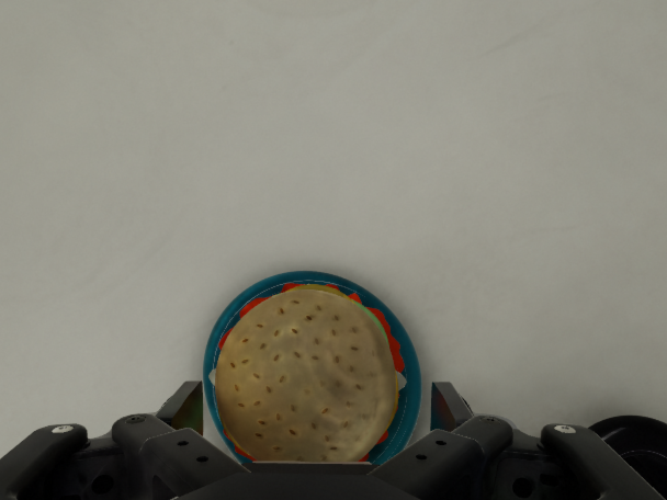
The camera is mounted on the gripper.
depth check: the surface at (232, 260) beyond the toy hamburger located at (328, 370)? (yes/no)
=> Yes
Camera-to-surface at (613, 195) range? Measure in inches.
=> Approximately 9.9 in
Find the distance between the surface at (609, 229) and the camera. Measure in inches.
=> Approximately 9.7 in
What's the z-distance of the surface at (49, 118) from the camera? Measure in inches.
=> Approximately 10.0 in
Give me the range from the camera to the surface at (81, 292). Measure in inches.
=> Approximately 9.3 in
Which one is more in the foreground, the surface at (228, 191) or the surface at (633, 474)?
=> The surface at (633, 474)
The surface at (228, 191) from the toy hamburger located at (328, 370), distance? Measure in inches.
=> Approximately 4.8 in
